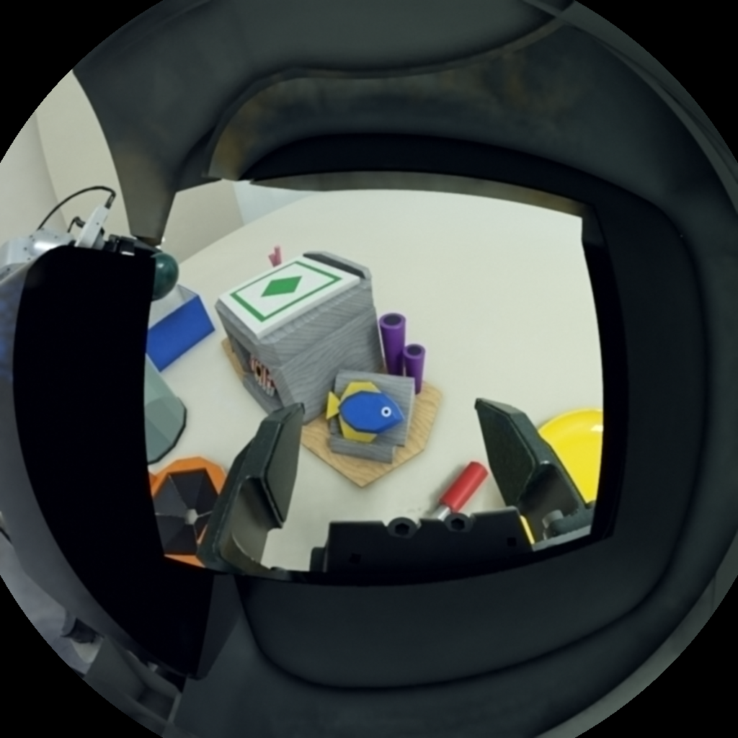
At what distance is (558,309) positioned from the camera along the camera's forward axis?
14.56 inches

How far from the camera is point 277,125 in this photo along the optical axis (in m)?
0.012

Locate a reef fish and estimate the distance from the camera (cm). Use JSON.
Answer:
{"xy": [367, 416], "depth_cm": 22.9}

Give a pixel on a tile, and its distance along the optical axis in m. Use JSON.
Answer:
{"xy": [292, 279], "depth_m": 0.263}

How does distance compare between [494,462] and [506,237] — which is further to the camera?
[506,237]

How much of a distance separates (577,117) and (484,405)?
4.58 inches

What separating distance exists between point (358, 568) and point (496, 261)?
56.8cm

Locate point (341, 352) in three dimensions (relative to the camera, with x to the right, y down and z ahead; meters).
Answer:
(-0.025, -0.014, 0.257)

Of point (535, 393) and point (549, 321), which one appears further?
point (549, 321)

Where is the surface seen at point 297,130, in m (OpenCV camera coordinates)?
(-0.004, -0.015, 0.013)

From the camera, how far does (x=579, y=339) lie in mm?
319

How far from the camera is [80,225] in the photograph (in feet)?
0.643

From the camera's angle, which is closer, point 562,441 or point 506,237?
point 562,441

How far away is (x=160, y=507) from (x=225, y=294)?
21.6cm

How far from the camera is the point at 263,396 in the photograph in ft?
0.942

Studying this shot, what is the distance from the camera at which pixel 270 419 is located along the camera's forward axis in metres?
0.096

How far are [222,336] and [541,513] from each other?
1.463 feet

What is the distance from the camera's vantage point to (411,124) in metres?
0.013

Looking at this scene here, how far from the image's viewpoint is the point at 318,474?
0.774 feet
